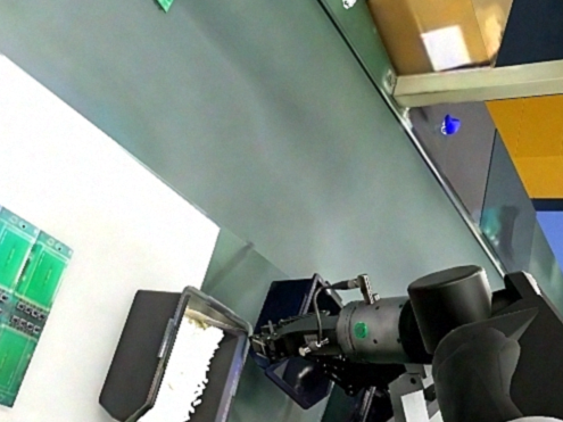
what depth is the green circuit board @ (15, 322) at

58.4 cm

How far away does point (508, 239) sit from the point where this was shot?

194.1 cm

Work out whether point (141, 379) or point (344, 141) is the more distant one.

point (344, 141)

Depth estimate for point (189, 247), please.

79.3 cm

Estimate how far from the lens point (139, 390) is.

65.2 cm

